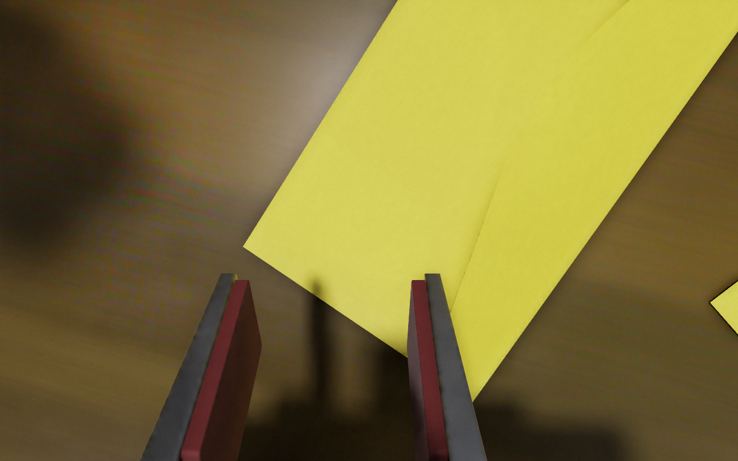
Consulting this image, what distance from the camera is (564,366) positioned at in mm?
194

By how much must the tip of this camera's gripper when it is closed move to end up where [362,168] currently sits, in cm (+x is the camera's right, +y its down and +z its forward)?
(0.6, -4.4, 7.3)

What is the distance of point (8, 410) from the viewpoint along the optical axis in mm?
219

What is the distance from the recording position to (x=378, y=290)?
194mm

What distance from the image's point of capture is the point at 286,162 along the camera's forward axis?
0.200 meters

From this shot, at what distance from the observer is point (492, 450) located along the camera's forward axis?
7.82 inches

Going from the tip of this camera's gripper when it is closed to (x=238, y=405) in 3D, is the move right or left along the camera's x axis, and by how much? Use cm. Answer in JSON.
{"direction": "left", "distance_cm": 1.8}

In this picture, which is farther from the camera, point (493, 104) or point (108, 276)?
point (108, 276)

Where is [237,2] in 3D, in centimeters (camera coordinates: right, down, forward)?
(-5.2, -9.1, 19.8)

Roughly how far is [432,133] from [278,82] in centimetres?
6.5

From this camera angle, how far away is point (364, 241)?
19.3 centimetres

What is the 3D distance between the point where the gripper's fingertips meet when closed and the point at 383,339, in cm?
8.3

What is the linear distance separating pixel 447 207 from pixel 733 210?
0.106m

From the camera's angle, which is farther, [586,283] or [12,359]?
[12,359]

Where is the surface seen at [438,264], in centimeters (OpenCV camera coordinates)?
(2.7, 1.3, 19.1)

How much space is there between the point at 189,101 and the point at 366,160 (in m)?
0.077

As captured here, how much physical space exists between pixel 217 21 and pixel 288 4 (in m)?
0.030

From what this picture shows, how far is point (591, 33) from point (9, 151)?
0.238 m

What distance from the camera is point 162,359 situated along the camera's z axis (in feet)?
0.689

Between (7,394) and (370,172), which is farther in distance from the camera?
(7,394)

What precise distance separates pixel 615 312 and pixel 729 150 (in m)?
0.072

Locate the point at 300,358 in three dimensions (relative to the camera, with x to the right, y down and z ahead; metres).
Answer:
(-0.028, 0.052, 0.204)

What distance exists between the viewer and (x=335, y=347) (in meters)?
0.202

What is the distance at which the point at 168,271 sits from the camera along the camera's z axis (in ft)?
0.680

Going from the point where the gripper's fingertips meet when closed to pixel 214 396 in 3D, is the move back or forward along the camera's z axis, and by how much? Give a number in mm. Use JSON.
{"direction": "back", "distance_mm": 31}
